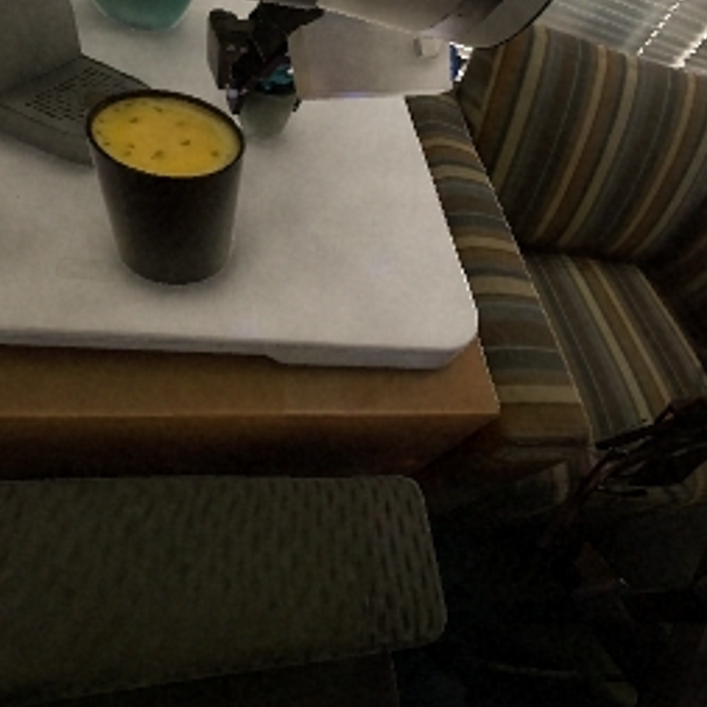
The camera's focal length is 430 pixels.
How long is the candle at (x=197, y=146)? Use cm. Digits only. 12.8
